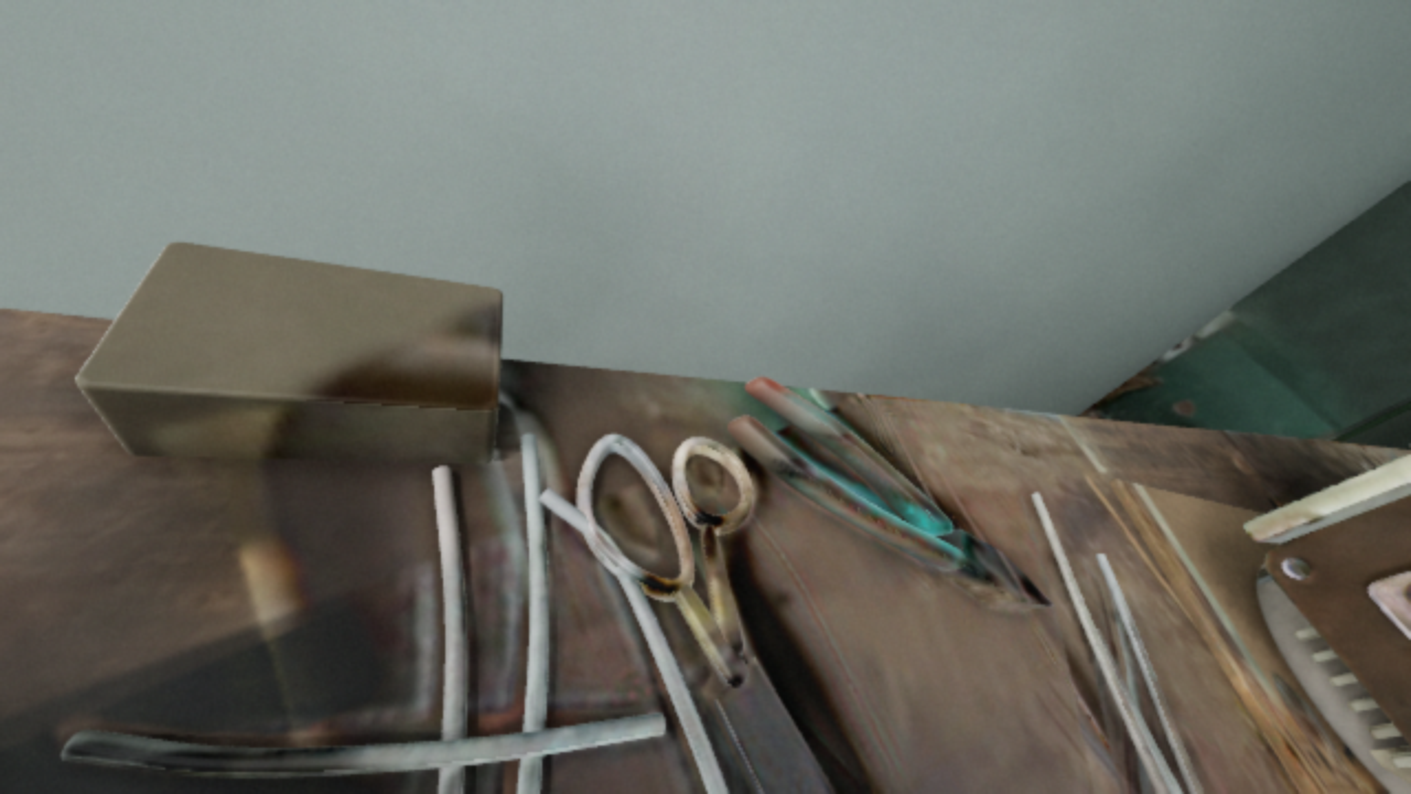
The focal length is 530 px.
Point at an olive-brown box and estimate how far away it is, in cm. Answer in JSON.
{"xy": [431, 382], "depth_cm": 19.7}
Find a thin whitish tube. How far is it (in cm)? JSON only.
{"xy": [539, 543], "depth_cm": 20.5}
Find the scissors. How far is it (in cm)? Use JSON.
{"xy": [783, 764], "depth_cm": 18.7}
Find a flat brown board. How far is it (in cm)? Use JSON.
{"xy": [1233, 614], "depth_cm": 33.8}
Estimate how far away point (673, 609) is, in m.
0.214
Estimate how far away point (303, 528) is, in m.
0.185
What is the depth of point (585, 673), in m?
0.188
